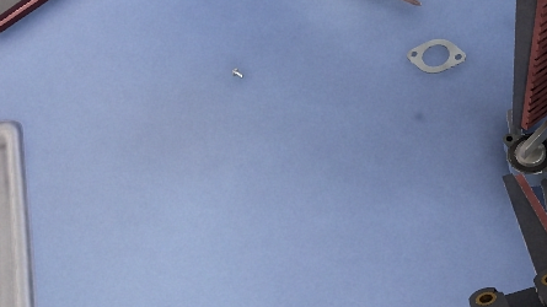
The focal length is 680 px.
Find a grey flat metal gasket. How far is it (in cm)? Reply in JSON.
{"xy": [454, 49], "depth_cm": 33.9}
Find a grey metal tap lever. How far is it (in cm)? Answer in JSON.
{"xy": [527, 151], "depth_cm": 27.8}
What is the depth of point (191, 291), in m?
0.330
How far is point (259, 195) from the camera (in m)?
0.342
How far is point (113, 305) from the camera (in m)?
0.343
